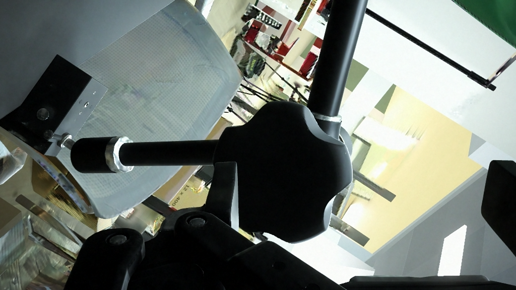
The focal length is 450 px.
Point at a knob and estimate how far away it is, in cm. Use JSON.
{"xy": [288, 141], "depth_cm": 21.6}
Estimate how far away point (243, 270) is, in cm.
8.9
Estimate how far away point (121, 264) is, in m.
0.097
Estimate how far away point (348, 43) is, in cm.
25.9
